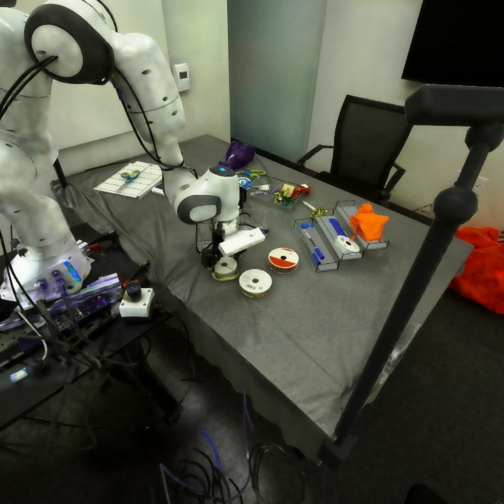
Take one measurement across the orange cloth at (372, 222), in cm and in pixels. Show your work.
Real span ≈ 10.9 cm
Opposite edges: (352, 221), (385, 223)
Span in pixels = √((385 - 352)² + (223 - 221)²) = 33 px
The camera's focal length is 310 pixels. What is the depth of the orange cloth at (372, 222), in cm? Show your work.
Distance from the camera = focal length × real span / span in pixels = 310 × 10.9 / 33 = 102.4 cm
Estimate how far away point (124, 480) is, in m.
1.18
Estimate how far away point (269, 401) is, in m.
0.81
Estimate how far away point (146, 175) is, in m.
1.49
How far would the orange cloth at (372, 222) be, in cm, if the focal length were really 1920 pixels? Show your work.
Distance from the camera = focal length × real span / span in pixels = 1920 × 10.9 / 33 = 634.2 cm
